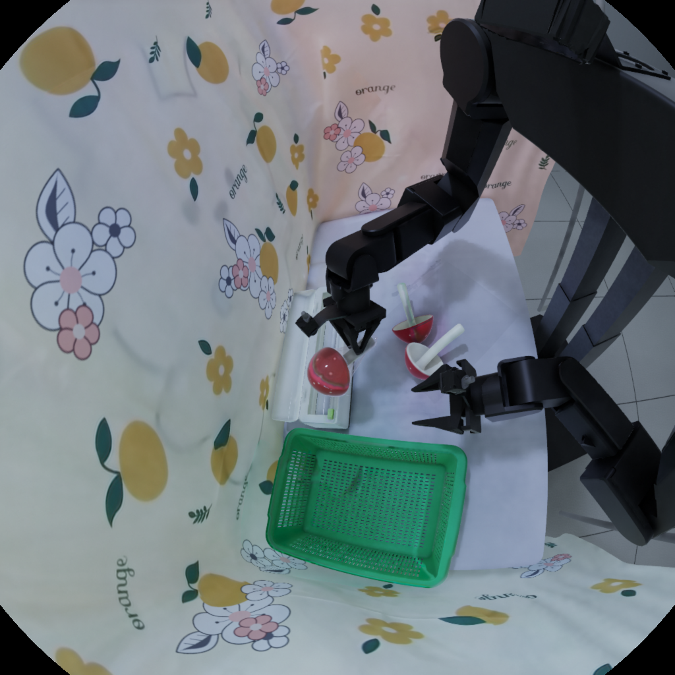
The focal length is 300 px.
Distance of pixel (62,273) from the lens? 17.6 centimeters
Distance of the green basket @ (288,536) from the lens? 51.6 centimeters
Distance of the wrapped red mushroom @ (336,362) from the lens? 50.8 centimeters
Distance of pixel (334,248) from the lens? 44.2 centimeters
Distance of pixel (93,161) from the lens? 17.9 centimeters
